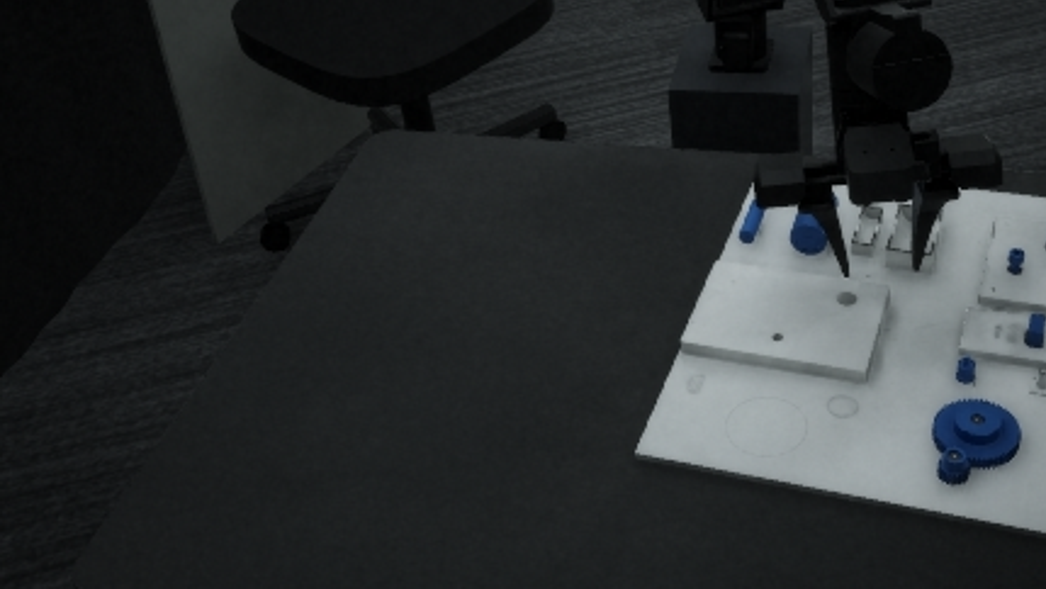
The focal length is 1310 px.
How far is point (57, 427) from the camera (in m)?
2.159
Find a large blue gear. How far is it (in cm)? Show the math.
Position in the image: (996, 446)
Edge pixels: (936, 415), (1018, 449)
Apparent size = √((1018 - 936)² + (449 - 415)²) = 89 px
Physical size ≈ 6.3 cm
Distance = focal length × physical size / apparent size = 1310 × 6.3 / 89 = 92.7 cm
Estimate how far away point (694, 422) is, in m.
1.005
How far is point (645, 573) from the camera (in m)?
0.906
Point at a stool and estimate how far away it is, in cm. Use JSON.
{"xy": [465, 8], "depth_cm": 215.9}
